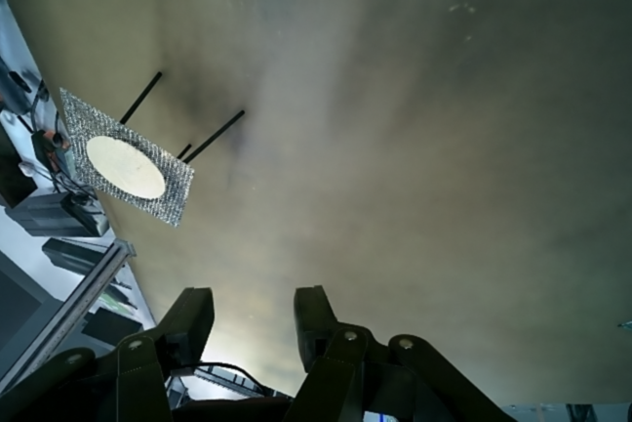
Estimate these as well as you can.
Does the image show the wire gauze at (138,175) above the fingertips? yes
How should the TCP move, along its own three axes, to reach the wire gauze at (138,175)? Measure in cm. left: 12, up: 7, forward: 13
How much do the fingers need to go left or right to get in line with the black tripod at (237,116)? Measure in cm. left: 3
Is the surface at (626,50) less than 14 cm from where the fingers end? no
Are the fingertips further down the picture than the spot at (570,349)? no
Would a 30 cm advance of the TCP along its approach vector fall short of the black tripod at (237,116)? no
